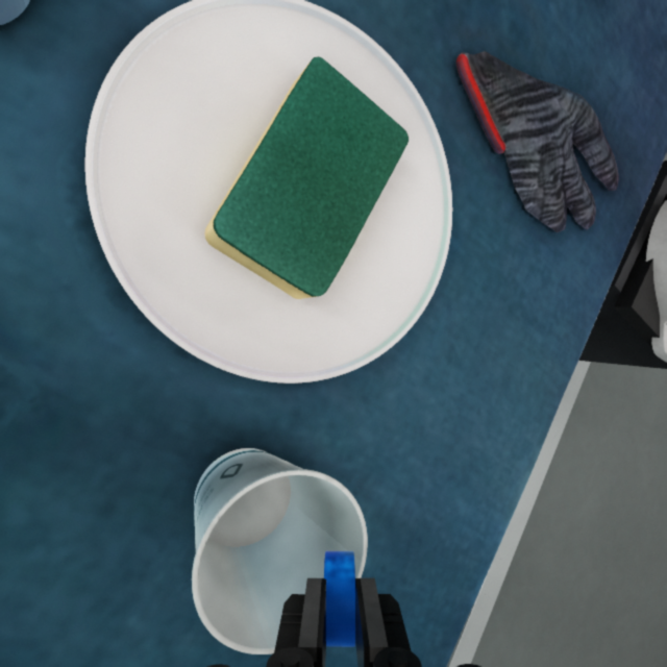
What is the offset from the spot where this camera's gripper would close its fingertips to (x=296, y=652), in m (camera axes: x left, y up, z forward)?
(0.012, 0.013, -0.035)

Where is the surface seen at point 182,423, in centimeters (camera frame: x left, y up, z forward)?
(7.9, -4.7, 24.0)

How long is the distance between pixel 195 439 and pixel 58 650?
11.5 cm

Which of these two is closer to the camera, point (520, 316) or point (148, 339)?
point (148, 339)

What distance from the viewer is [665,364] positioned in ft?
1.473

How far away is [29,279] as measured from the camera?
210mm

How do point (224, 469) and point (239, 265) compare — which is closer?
point (224, 469)

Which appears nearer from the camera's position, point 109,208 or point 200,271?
point 109,208

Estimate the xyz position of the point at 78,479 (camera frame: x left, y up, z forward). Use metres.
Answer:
(0.123, -0.071, 0.221)

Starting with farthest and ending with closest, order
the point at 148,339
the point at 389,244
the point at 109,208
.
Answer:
the point at 389,244
the point at 148,339
the point at 109,208

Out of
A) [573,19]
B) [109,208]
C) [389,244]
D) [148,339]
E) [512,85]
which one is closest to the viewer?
[109,208]

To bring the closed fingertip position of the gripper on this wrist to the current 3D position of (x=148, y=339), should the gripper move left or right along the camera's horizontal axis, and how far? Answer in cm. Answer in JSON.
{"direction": "left", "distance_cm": 9.6}

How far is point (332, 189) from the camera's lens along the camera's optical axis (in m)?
0.231

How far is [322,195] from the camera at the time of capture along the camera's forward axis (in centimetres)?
22.9

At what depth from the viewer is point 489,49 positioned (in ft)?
1.039

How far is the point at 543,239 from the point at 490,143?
0.083 metres

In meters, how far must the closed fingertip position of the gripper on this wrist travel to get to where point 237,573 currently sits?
0.091

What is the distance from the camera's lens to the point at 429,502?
0.309 m

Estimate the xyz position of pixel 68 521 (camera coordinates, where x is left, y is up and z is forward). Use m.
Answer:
(0.127, -0.090, 0.220)

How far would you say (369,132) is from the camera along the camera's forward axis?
238 mm

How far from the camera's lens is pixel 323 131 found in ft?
0.747

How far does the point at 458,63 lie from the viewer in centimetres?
30.0

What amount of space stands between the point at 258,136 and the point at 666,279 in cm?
34.3

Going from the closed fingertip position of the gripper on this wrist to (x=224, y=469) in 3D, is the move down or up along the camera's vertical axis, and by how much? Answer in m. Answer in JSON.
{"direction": "up", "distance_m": 0.029}

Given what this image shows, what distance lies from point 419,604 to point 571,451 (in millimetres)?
1316

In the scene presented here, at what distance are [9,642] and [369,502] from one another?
192mm

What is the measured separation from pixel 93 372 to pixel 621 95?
1.444 ft
